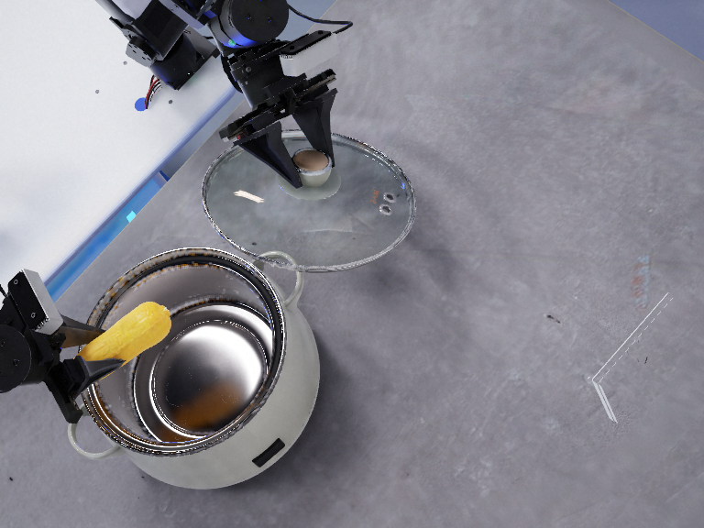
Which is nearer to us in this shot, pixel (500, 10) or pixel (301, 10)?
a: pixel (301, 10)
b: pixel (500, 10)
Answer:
b
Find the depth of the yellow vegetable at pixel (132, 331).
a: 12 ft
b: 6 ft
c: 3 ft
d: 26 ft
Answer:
b
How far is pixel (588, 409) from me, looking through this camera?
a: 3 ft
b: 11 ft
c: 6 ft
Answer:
c
